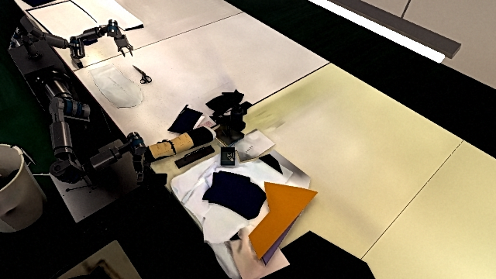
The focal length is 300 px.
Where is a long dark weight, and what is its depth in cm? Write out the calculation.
Location: (196, 156)
Opposite edges: (176, 164), (212, 147)
Apparent size = √((212 - 176)² + (164 - 147)²) = 40 px
Physical size ≈ 25.2 cm
Distance from the camera = focal length × physical size / apparent size = 300 × 25.2 / 40 = 189.0 cm
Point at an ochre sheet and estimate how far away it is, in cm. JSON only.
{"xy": [284, 198], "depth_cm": 167.2}
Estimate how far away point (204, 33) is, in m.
2.906
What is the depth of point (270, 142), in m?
2.002
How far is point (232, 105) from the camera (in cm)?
222.5
